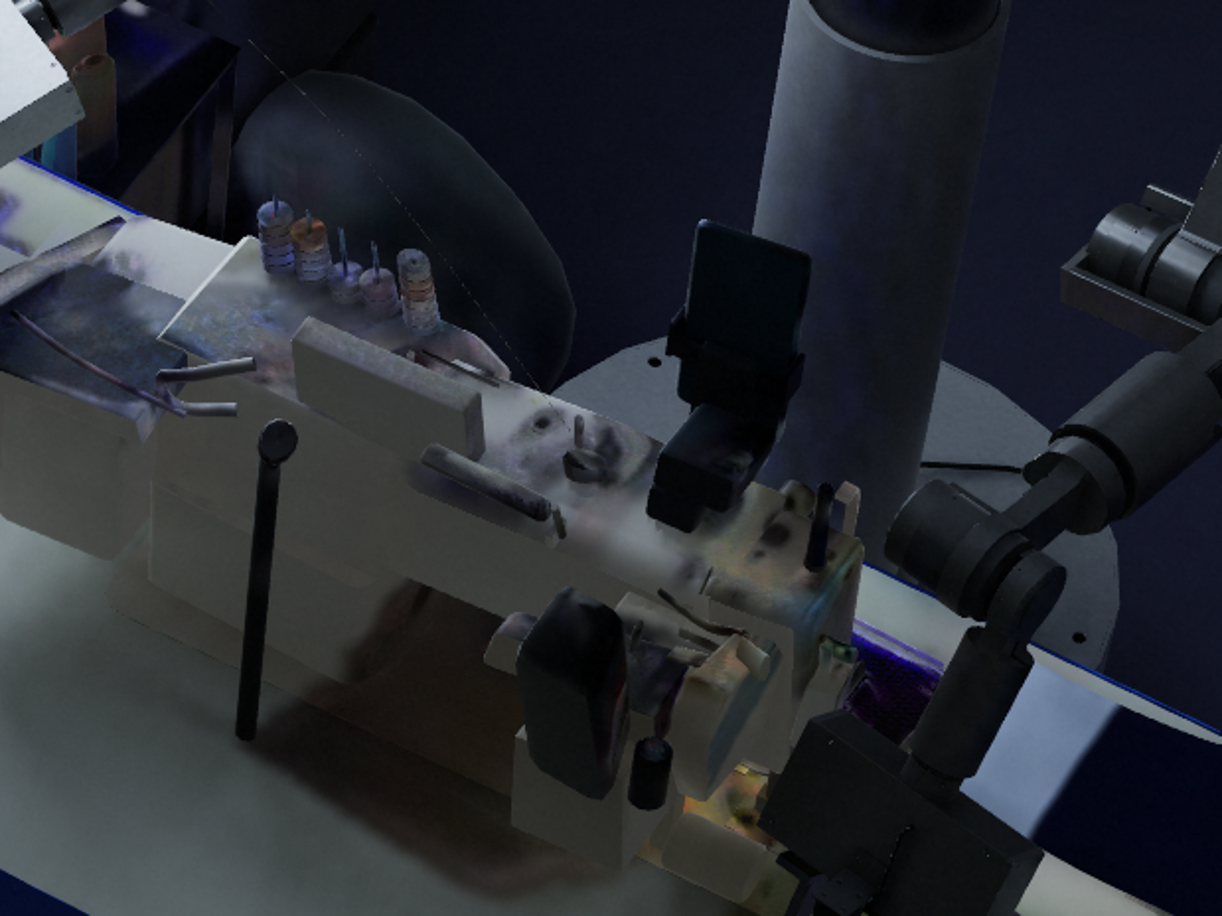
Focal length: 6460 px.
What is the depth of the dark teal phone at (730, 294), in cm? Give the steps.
Physical size: about 7.8 cm
Endpoints: (689, 281), (803, 319)
Apparent size = sqrt((803 - 689)^2 + (319 - 281)^2) = 120 px
Distance from the camera = focal length * physical size / apparent size = 6460 * 7.8 / 120 = 419.9 cm
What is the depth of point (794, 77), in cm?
472.9
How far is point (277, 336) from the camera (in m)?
4.271
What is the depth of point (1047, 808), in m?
4.326
